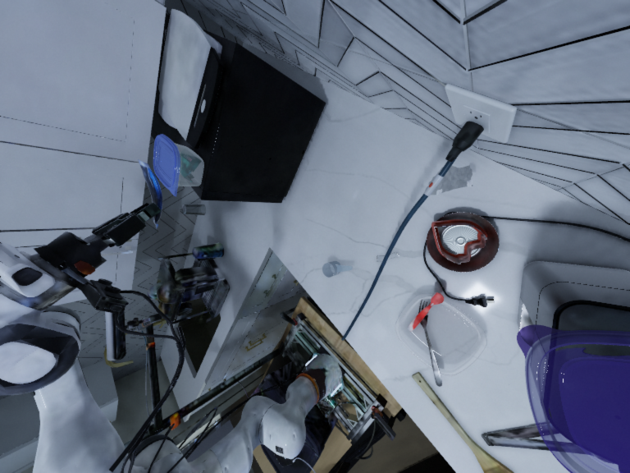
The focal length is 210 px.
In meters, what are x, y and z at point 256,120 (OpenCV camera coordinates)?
(-0.152, -0.301, 0.556)

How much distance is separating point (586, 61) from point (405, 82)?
0.231 meters

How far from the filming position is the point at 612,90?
0.136 metres

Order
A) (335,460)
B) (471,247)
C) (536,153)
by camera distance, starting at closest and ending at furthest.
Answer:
(536,153), (471,247), (335,460)

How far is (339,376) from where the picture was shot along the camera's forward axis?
0.919 meters

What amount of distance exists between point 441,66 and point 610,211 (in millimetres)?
390

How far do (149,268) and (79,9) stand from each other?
4.182ft

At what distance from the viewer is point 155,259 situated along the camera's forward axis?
135.6cm

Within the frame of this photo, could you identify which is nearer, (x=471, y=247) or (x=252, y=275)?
(x=471, y=247)

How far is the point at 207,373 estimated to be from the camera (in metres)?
1.437

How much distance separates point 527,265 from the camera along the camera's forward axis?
0.428 metres

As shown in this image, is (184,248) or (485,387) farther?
(184,248)

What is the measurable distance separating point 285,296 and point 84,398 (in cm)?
107.8

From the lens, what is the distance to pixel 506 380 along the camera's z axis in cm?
46.9

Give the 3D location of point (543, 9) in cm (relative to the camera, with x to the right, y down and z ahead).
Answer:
(12.1, -12.0, 11.3)

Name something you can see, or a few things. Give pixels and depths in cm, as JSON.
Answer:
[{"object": "clear container", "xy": [193, 162], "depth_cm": 53.4}, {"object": "socket", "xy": [485, 114], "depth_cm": 24.8}]

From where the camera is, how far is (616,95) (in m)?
0.138

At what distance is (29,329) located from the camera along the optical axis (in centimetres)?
31.0
